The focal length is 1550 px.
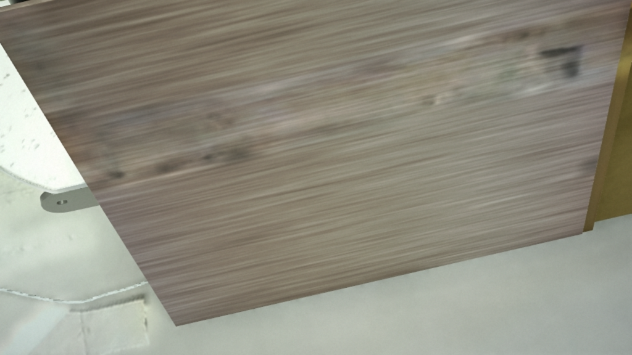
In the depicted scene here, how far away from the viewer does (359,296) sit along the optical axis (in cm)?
226.4

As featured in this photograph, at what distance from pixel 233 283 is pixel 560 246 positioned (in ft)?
1.600

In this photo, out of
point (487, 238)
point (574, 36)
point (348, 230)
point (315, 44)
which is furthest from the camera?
point (487, 238)

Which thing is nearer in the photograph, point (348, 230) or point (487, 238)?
point (348, 230)

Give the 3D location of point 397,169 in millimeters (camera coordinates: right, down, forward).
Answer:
(99, -10, 1893)

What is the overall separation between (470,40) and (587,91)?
244 millimetres

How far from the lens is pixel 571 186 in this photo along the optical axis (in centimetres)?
207.6

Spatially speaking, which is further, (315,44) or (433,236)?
(433,236)

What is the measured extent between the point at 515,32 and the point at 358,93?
0.600 feet

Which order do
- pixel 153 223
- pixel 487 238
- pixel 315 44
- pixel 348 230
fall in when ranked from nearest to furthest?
pixel 315 44 → pixel 153 223 → pixel 348 230 → pixel 487 238

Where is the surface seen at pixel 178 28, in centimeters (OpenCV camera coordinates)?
(-12.9, -14.1, 146.2)

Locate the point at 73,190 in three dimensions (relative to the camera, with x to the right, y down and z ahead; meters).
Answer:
(-0.294, 0.016, 1.877)

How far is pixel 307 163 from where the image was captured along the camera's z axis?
71.58 inches

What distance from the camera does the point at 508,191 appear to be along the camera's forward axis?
2.046 m

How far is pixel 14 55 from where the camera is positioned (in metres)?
1.444

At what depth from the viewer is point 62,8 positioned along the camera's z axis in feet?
4.542

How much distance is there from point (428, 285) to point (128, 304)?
44.2 centimetres

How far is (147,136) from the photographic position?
1.663 metres

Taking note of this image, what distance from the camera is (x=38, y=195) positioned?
2.369 metres

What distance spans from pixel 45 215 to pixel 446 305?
0.622m

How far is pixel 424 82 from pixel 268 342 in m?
0.689

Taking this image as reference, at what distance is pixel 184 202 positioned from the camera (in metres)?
1.850

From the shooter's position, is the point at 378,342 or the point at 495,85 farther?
the point at 378,342
